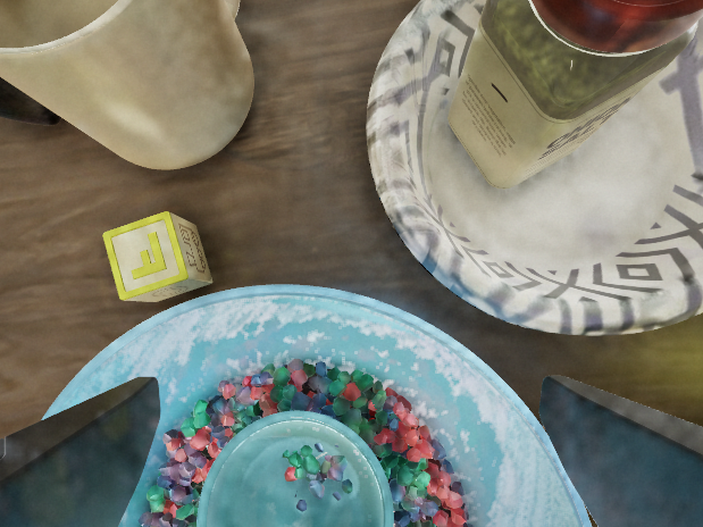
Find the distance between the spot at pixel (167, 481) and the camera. The spot at pixel (167, 481) has a depth from the camera of 18.1 cm.
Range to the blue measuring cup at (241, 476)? The scene depth at the blue measuring cup at (241, 476) is 17.5 cm.
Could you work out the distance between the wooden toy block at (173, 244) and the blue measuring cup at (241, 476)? Measured point to point, the wooden toy block at (173, 244) and the blue measuring cup at (241, 476) are 9.1 cm apart.
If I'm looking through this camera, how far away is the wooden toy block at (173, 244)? In this image, the depth of the wooden toy block at (173, 244) is roughly 18.3 cm.
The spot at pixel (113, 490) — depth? From the look of it, the spot at pixel (113, 490) is 8.4 cm from the camera.
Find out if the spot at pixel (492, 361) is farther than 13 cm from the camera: Yes
